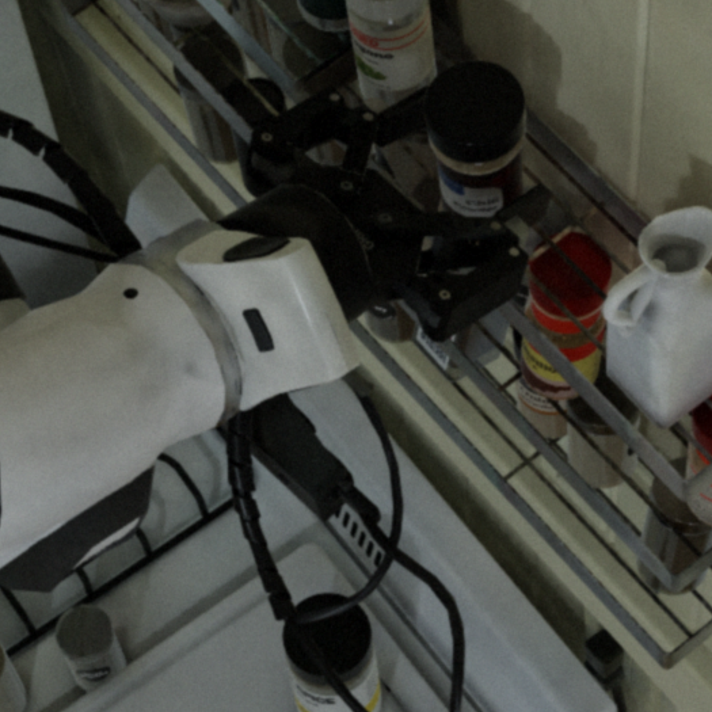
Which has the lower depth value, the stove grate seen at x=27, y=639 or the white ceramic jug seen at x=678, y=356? white ceramic jug
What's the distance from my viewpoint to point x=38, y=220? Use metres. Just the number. 2.10
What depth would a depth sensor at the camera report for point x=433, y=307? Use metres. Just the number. 1.14
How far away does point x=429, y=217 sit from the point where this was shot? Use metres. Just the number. 1.17
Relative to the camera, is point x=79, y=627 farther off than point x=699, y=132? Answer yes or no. yes
